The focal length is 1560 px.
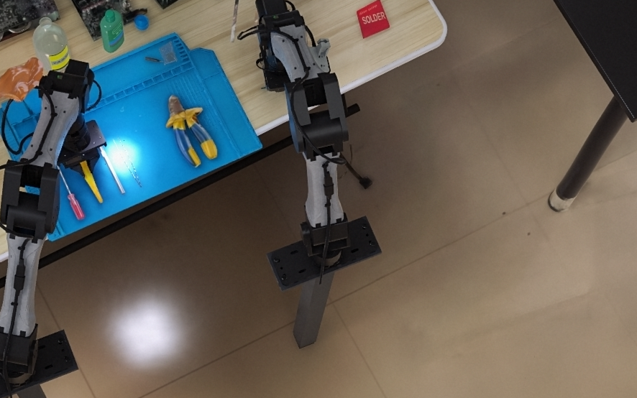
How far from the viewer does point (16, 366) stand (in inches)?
111.66

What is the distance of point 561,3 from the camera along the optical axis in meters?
3.215

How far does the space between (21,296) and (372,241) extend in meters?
0.690

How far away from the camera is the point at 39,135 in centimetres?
272.2

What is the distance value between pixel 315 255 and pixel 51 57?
0.646 meters

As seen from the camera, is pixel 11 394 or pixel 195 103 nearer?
pixel 11 394

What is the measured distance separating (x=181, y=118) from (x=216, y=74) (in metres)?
0.124

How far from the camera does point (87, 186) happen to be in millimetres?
3049

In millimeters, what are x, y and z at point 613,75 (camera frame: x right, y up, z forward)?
(600, 250, 3171)

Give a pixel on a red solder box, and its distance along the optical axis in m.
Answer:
(373, 24), 3.193 m

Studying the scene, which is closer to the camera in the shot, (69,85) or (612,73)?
(69,85)

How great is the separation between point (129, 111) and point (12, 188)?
1.578ft

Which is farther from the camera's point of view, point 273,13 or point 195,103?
point 195,103

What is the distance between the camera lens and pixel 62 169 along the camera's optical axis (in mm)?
3056

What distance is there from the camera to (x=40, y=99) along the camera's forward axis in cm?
308.7

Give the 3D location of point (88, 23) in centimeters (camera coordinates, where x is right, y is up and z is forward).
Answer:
(-46.3, 35.4, 315.4)

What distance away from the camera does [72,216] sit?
119.21 inches

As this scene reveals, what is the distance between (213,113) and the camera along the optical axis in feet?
10.212

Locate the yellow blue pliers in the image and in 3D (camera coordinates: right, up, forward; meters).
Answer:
[200,134], at (-0.231, 0.127, 3.078)
